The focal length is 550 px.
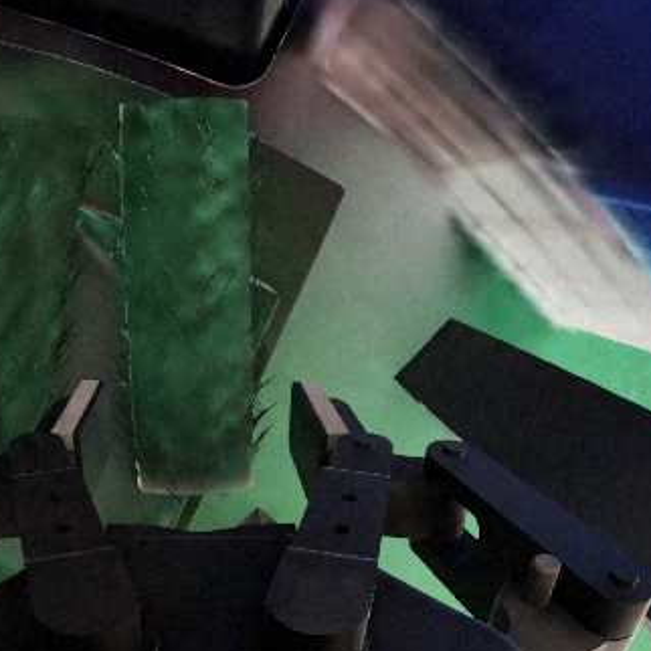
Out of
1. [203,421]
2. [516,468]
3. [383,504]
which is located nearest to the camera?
[383,504]

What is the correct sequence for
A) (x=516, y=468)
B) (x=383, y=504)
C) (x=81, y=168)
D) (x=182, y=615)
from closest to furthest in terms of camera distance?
(x=182, y=615), (x=383, y=504), (x=81, y=168), (x=516, y=468)

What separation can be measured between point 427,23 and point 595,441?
16.51 inches

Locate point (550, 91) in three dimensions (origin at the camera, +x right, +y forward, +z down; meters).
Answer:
(0.192, 0.406, -0.187)

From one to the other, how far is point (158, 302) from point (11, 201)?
6.2 centimetres

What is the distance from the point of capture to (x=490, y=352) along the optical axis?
2.479ft

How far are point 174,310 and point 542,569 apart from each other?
140mm

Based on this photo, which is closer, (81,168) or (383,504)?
(383,504)

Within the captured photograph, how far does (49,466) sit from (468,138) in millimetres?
662

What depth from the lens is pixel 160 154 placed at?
16.9cm

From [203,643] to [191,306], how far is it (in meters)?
0.134

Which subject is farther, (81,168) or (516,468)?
(516,468)

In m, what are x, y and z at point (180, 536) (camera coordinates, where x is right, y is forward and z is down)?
(-0.022, 0.080, 0.033)

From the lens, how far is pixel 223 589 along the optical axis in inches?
2.72

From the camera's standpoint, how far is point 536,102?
44.1cm

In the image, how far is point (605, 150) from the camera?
0.417 meters

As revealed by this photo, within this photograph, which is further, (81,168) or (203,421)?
(203,421)

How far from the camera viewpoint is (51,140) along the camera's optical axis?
160 millimetres

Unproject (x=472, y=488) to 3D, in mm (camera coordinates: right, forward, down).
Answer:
(28, 99, 30)

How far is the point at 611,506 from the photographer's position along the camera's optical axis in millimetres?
425

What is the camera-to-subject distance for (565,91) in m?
0.389

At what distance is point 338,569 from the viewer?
6.4 cm

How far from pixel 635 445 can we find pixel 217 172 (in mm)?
453
